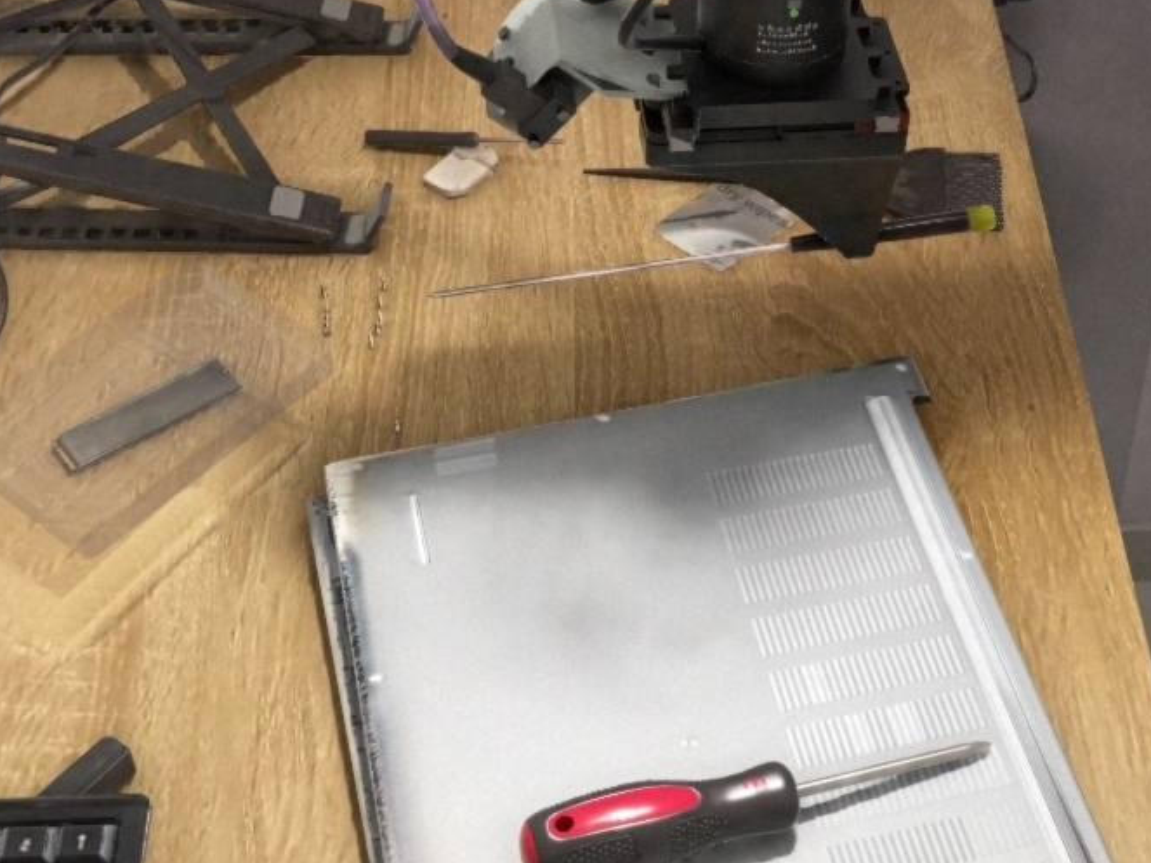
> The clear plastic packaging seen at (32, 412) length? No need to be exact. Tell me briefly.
Best guess, 14 centimetres.
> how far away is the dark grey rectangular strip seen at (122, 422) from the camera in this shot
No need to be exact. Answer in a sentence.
I'd say 89 centimetres.
